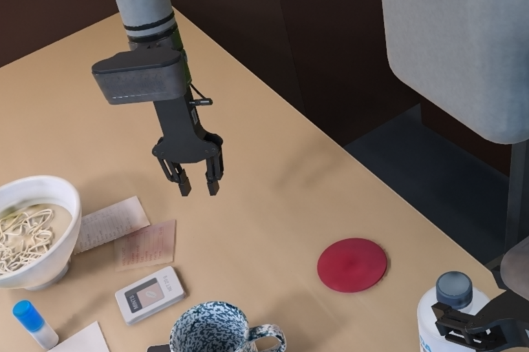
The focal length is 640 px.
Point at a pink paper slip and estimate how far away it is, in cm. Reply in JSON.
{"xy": [161, 243], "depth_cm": 95.3}
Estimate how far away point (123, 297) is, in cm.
88.8
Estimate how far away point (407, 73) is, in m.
0.68
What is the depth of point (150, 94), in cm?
66.0
